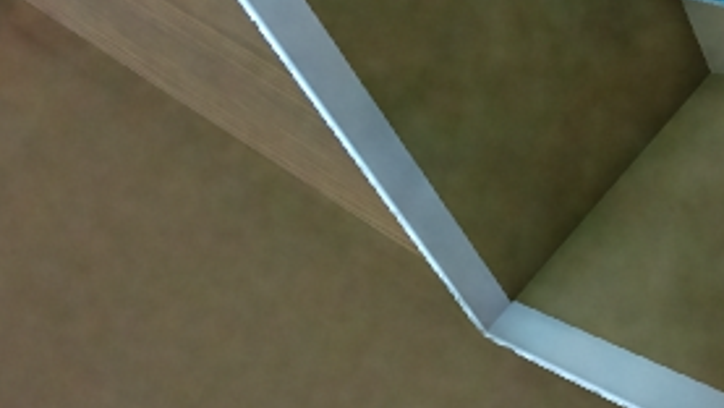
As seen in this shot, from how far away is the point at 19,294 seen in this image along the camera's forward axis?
0.70m

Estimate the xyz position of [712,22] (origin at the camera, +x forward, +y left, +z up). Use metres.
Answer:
(0.245, -0.094, 0.049)

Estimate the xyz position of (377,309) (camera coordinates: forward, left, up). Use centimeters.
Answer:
(60.7, -1.2, -6.6)

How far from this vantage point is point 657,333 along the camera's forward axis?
0.20 metres

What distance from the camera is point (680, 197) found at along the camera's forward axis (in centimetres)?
23.1

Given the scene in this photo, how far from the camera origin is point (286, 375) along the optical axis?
1.967 ft

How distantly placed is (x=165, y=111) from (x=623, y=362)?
0.61 metres

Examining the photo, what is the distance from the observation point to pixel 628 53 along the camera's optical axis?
242mm

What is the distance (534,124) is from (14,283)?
56.3 cm

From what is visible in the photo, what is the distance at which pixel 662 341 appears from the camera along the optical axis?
0.666 ft

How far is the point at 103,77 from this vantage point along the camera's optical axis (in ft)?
2.69

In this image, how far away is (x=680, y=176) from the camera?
0.24m

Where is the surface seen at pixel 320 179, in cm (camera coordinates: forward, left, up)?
(65.3, 2.6, 1.7)

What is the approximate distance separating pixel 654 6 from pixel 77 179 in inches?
23.21

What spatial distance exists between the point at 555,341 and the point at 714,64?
0.316 feet

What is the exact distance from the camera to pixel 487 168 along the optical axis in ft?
0.74
